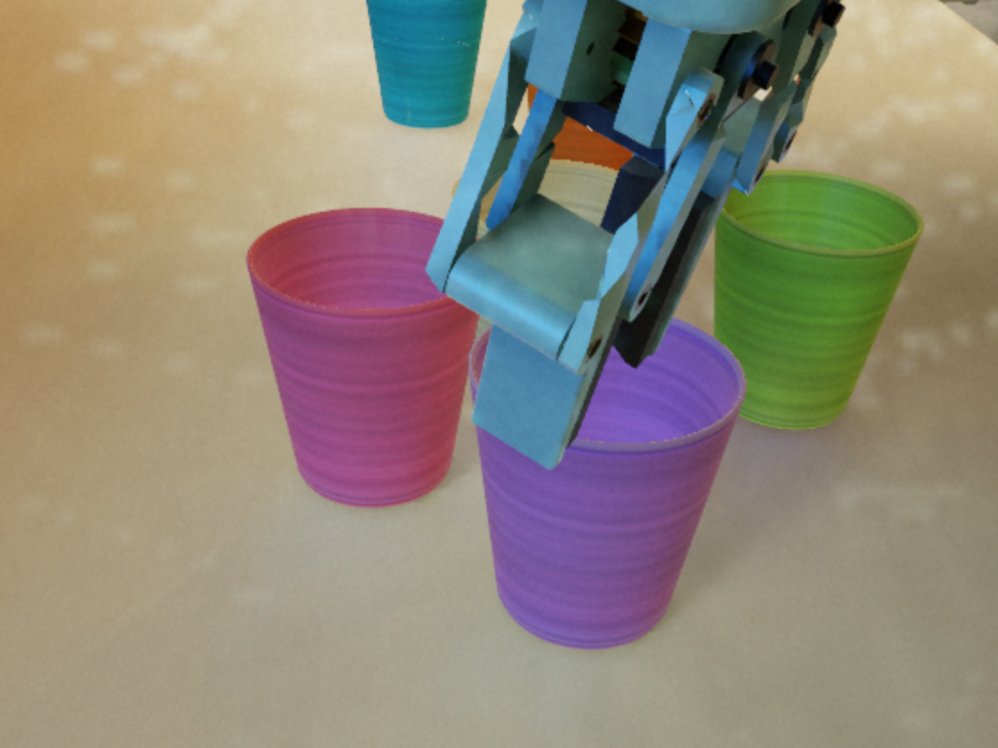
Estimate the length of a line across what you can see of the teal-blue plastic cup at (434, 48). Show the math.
Real span ≈ 6.5 cm
Edges: (373, 48), (478, 48)
Apparent span = 478 − 373 = 105 px
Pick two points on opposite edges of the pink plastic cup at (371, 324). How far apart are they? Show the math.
Real span ≈ 10.4 cm
Edges: (342, 208), (415, 498)
Apparent span = √((415 − 342)² + (498 − 208)²) = 299 px
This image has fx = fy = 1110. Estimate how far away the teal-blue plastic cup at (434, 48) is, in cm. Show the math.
Distance from the camera = focal length × real span / apparent span = 1110 × 6.5 / 105 = 68.7 cm
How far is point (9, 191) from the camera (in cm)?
58.6
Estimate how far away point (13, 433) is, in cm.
40.7
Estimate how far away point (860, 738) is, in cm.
31.1
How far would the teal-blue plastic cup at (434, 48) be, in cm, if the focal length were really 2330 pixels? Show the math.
Distance from the camera = focal length × real span / apparent span = 2330 × 6.5 / 105 = 144.2 cm
